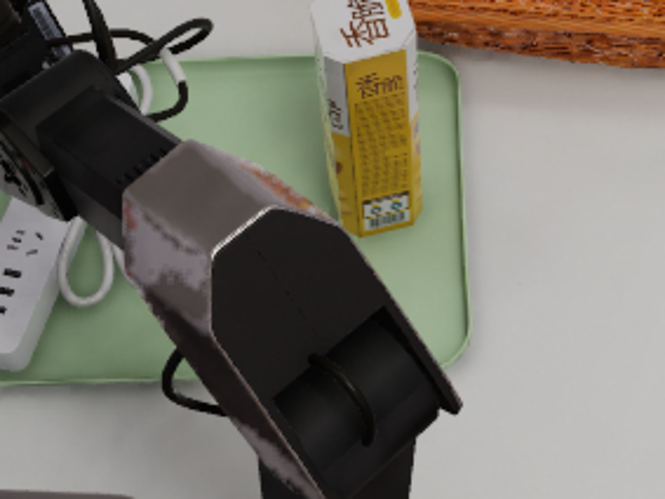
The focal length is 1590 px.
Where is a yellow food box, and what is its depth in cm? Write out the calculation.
Location: (370, 163)
Endpoints: (322, 112), (417, 101)
Span in pixels = sqrt((417 - 322)^2 + (112 - 101)^2) = 96 px
Physical span: about 6.2 cm
Distance from the camera = focal length * physical span / span in pixels = 1590 * 6.2 / 96 = 102.7 cm
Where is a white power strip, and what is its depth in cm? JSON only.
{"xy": [10, 323], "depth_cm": 106.2}
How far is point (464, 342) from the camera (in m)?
1.059
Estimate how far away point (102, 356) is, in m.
1.078
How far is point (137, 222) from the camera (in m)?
0.657
